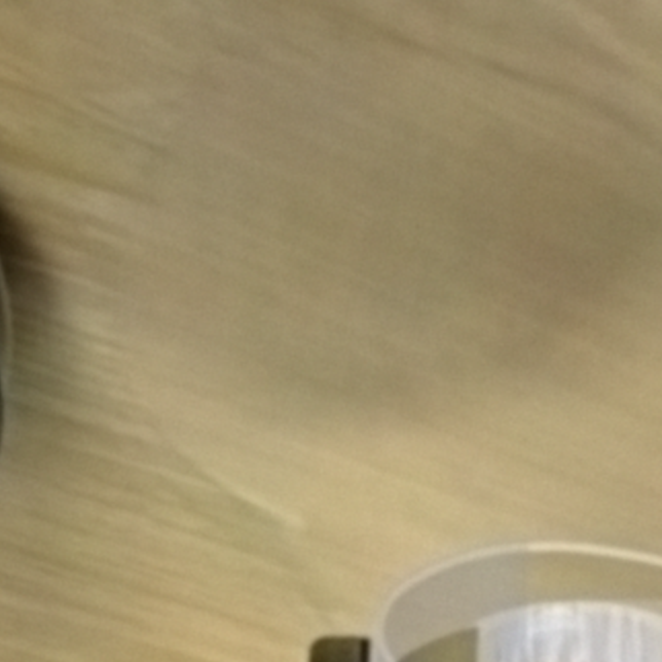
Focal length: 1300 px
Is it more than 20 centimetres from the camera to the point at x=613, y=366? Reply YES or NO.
YES.
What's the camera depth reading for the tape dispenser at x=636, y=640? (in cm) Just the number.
15.0
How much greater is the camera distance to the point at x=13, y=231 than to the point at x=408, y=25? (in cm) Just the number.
3.9
